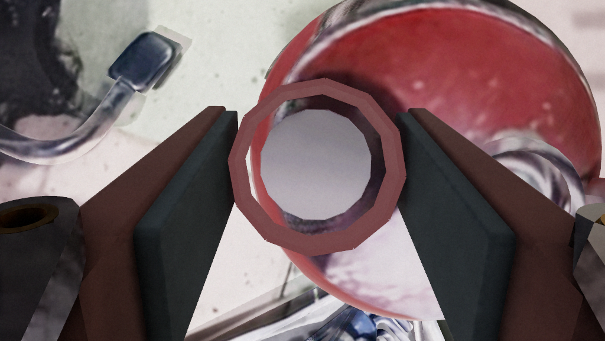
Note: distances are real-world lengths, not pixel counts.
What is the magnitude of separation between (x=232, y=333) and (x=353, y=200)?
0.965 ft

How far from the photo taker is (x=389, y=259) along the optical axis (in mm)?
128

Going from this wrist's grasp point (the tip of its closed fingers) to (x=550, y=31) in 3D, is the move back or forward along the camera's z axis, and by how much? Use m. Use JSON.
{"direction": "forward", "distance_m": 0.029}

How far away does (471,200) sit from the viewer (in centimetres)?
5.9

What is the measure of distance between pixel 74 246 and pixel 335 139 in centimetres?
7.8

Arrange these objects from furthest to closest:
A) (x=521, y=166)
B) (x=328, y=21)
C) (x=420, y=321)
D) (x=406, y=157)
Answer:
(x=420, y=321) > (x=328, y=21) > (x=521, y=166) > (x=406, y=157)

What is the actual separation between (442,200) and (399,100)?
0.058 m

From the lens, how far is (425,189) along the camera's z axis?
0.077 m

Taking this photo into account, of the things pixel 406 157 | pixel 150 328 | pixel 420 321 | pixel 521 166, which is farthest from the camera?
pixel 420 321

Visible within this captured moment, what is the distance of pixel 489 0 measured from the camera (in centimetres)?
13.5

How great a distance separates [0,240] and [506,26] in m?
0.132

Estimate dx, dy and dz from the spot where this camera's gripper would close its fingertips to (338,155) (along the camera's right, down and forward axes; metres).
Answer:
(0.006, 0.001, 0.001)

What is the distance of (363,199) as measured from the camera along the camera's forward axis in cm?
12.4

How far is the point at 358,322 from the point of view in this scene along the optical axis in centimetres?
36.6

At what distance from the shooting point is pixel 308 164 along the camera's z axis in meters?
0.110

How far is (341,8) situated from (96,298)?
12.8 cm

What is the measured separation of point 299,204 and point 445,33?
2.49 inches

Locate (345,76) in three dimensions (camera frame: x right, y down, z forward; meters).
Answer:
(0.012, -0.027, 0.127)

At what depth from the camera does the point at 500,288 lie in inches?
2.04

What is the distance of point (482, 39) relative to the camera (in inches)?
4.88

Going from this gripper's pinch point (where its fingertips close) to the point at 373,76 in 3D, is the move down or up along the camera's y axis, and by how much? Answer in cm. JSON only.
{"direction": "up", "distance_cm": 2.1}

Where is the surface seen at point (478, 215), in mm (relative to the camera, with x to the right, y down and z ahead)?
(22, 6, 54)

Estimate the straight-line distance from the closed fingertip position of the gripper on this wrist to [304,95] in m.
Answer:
0.014

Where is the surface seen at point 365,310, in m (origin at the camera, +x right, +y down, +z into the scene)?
(0.022, 0.049, 0.158)

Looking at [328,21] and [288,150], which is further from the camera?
[328,21]

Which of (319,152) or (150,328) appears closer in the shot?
(150,328)

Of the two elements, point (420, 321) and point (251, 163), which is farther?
point (420, 321)
